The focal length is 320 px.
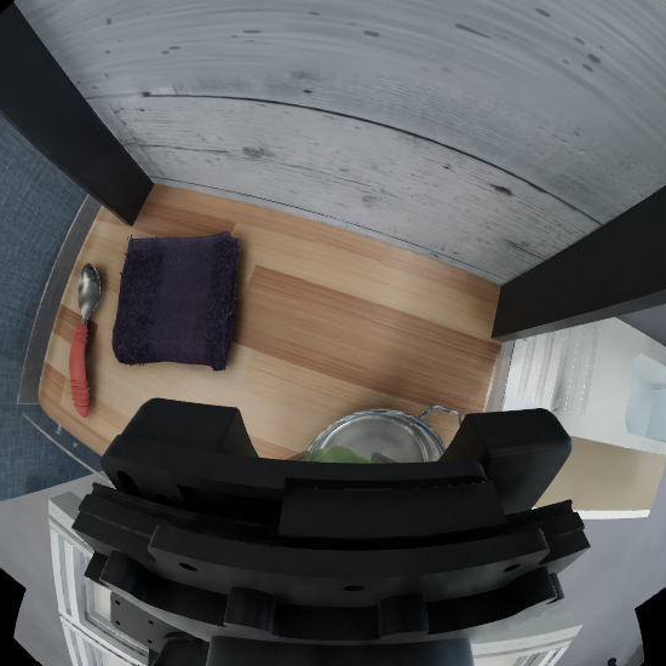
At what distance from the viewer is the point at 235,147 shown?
0.161 meters

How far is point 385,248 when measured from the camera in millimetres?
230

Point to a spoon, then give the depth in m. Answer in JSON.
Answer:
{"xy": [78, 375], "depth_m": 0.202}

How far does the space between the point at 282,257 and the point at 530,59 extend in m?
0.201

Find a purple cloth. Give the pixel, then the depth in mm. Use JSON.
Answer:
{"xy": [170, 321], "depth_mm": 212}

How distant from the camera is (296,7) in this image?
2.52 inches

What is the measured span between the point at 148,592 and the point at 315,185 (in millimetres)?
202

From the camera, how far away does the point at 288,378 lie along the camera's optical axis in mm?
218

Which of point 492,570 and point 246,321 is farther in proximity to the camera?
point 246,321

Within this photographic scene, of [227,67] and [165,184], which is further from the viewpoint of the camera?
[165,184]

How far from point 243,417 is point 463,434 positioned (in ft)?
0.622

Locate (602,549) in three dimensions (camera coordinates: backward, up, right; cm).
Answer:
(-63.6, -79.2, 94.8)

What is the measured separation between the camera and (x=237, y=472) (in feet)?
0.125

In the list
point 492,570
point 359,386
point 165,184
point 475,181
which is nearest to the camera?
point 492,570

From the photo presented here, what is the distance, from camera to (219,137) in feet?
0.503

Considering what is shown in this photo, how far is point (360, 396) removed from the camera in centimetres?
21.6

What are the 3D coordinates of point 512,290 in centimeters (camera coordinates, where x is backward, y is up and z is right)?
(-20.3, 3.1, 13.2)

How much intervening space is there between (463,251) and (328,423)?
0.151m

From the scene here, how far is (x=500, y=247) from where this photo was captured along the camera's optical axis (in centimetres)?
17.4
